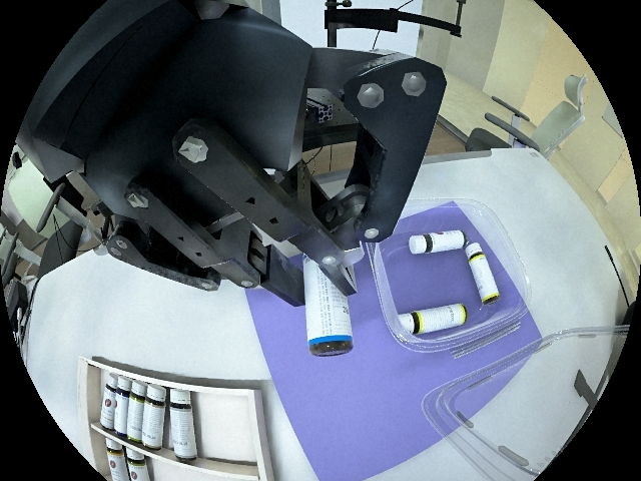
Depth estimate for the chair near (545, 131), please. Maybe 28.5 in.
how far away is pixel (205, 357) from the camera in this shot 7.5 in or so.
Give the depth of the white bottle near (153, 416) relative to the camera. That's 5.0 in.
Give me the range from the camera to pixel (253, 332). The depth is 8.3 in.
Between pixel (256, 397) and pixel (241, 332), what's closest to the camera? Pixel (256, 397) sits closer.
distance camera pixel (297, 356) Around 7.6 in.
Quick one: depth of pixel (310, 474)? Its depth is about 4.9 in.
What's the depth to pixel (507, 338)? Estimated at 7.2 in.
